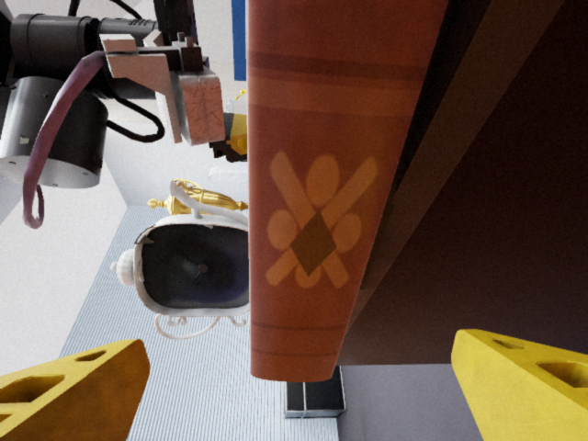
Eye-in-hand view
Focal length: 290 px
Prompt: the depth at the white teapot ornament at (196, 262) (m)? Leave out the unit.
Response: 0.445

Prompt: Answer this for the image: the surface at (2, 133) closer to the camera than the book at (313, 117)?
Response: no

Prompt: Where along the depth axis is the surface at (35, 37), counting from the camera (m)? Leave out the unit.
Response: 0.204

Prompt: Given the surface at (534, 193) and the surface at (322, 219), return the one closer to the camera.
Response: surface at (322, 219)

